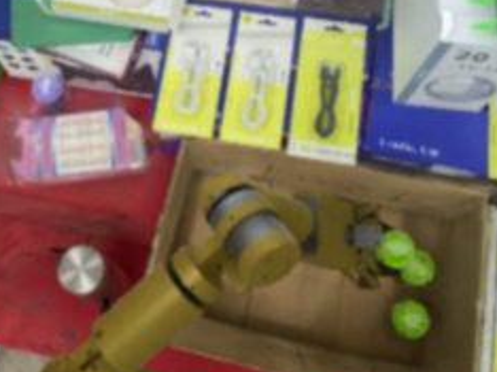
estimated width of the clear plastic package at pixel (x=113, y=147): 119 mm
the clear plastic package at pixel (x=113, y=147) distance from viewpoint: 1105 mm
the clear plastic package at pixel (x=113, y=147) span: 236 mm
